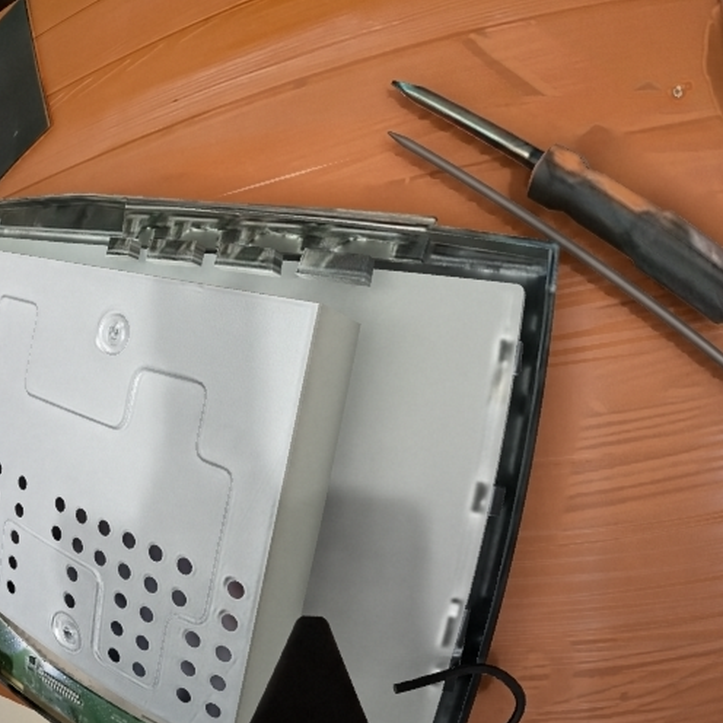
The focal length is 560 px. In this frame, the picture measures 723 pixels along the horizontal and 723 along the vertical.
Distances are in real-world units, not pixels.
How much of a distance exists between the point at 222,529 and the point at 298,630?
5.9cm

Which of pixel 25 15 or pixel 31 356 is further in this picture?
pixel 25 15

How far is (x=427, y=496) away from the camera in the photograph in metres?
0.156

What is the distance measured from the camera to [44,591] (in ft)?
0.510

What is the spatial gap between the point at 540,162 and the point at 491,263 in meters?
0.034

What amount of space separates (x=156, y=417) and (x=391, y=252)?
0.084 m

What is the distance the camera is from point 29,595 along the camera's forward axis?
0.517 feet

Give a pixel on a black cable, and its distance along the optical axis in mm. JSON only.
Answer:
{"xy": [445, 674], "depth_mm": 140}

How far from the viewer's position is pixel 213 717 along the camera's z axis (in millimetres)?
133

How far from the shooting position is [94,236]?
21.5cm

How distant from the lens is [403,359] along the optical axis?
16.2cm

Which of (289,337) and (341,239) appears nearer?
(289,337)

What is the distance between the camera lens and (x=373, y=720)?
0.153 meters

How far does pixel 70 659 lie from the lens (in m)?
0.150

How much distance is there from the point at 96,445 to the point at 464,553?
0.110 m

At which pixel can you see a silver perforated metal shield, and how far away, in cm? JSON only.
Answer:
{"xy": [48, 379], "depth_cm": 16.1}

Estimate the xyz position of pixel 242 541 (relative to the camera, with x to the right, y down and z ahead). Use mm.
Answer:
(-29, 46, 135)

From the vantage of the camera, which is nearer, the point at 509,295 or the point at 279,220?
the point at 509,295

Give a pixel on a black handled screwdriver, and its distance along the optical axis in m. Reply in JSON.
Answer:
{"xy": [643, 239], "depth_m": 0.144}

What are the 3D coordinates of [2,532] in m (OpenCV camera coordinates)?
(-0.124, 0.064, 0.164)
